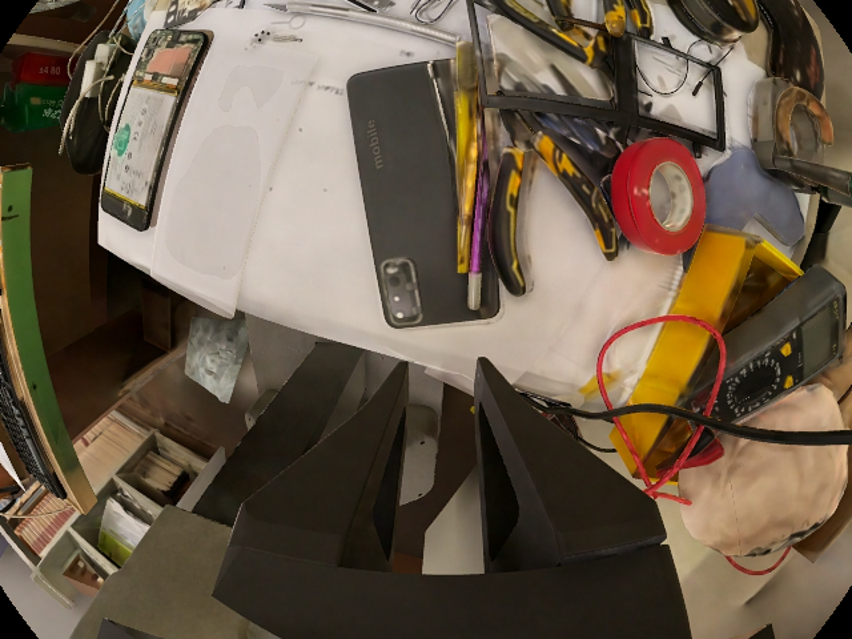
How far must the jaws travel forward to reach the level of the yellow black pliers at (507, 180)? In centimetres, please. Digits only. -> 10.7
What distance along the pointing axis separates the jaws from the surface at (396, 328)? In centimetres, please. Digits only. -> 9.5
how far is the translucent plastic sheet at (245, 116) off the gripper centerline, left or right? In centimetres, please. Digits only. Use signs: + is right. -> -12.3
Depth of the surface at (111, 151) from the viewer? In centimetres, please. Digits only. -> 18.0
